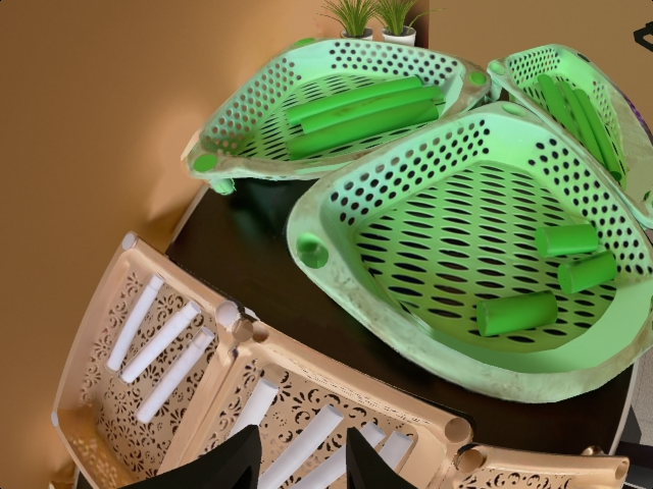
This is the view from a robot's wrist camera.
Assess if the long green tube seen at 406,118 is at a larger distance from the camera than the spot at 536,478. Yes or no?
Yes.
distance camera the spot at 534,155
~248 mm.
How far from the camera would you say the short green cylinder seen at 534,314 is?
~186 mm.
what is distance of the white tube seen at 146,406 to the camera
~213 mm.
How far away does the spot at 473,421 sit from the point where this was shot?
~143 mm.
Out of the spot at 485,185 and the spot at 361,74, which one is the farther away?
The spot at 361,74.
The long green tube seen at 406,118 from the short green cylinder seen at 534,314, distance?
~252 mm.
